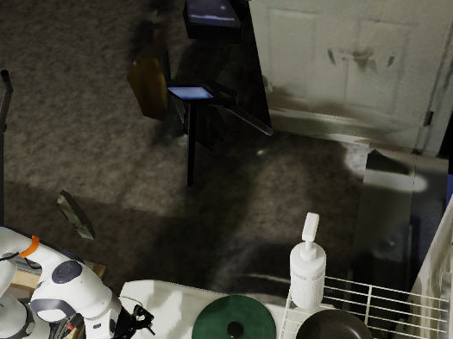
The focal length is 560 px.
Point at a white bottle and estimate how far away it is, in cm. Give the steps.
Pixel: (309, 272)
Endpoints: (290, 275), (325, 275)
Size in the image = 325 − 290 = 35 px
Physical size ≈ 7.3 cm
Depth = focal length × physical size / size in the image = 560 × 7.3 / 35 = 116.8 cm
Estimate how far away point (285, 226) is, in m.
2.94
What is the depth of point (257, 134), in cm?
329.8
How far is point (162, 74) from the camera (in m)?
2.72
